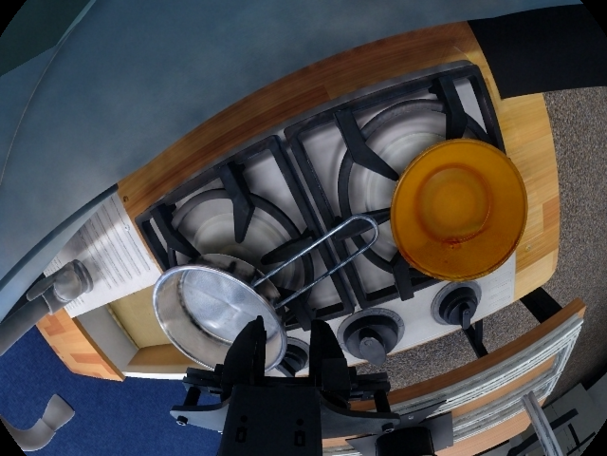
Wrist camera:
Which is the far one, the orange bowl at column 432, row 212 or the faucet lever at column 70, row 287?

faucet lever

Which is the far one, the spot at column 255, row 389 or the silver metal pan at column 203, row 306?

silver metal pan at column 203, row 306

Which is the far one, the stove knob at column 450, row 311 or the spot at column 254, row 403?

stove knob at column 450, row 311

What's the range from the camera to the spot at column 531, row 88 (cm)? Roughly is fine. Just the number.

9

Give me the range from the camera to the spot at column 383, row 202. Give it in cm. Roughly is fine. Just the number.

15

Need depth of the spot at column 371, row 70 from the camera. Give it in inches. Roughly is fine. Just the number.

5

